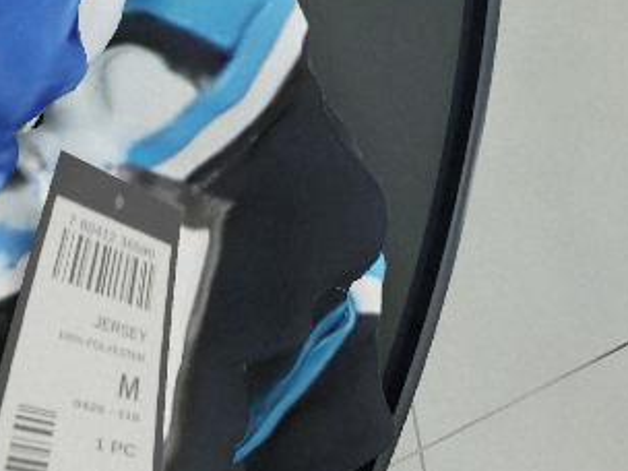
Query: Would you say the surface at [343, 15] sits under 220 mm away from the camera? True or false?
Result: False.
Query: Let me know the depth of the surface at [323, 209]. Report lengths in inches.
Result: The depth is 15 in.
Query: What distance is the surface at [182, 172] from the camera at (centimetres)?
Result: 36 cm from the camera.
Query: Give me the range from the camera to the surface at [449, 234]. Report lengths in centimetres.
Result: Around 44 cm.
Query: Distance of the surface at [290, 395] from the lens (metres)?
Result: Somewhere near 0.41 m.
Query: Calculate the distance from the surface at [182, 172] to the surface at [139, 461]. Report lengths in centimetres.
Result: 8 cm or so.
